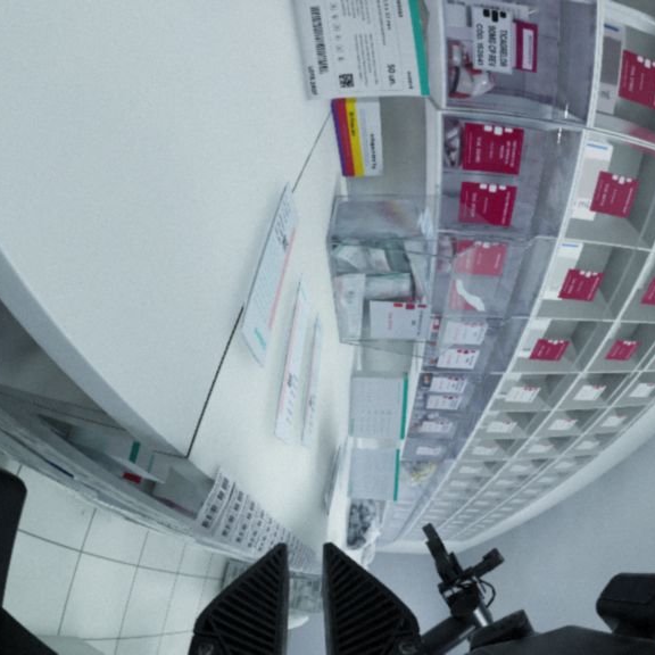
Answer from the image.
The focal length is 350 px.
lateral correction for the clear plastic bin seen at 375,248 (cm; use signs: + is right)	+8.2
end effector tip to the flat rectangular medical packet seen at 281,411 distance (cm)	11.7
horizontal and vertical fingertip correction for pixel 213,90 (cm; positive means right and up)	[-4.2, +19.2]
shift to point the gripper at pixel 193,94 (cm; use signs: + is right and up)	[-4.5, +18.1]
